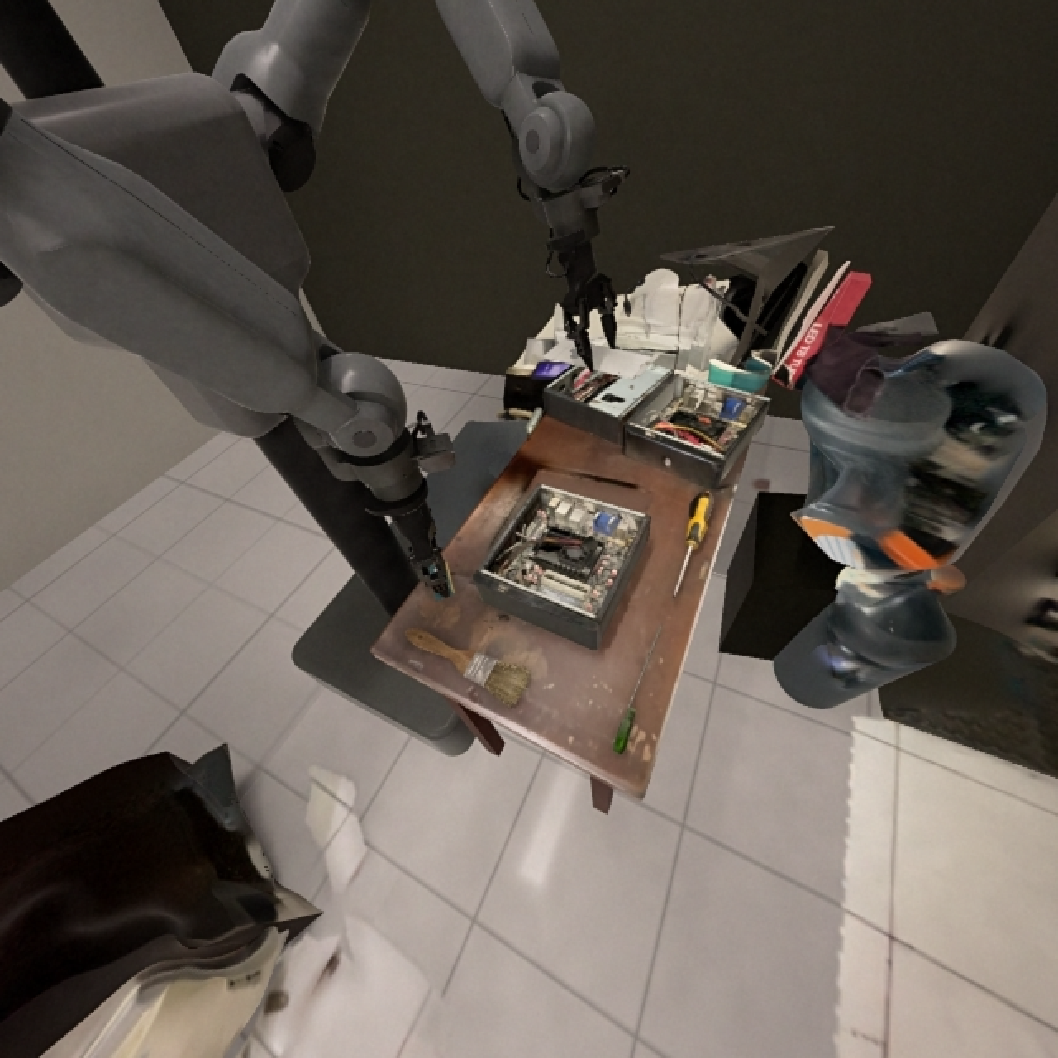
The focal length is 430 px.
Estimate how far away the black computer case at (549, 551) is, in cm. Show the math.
Actual span ≈ 20.7 cm
Endpoints: (504, 531), (626, 585)
Span in pixels = sqrt((626 - 504)^2 + (585 - 531)^2) = 133 px
Distance = focal length * actual span / span in pixels = 430 * 20.7 / 133 = 66.9 cm
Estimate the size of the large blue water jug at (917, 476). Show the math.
Actual span ≈ 42.7 cm
Endpoints: (908, 571), (930, 345)
Span in pixels = sqrt((930 - 908)^2 + (571 - 345)^2) = 227 px
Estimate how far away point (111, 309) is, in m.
0.257
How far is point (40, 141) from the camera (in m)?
0.223
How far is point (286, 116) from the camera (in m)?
0.589
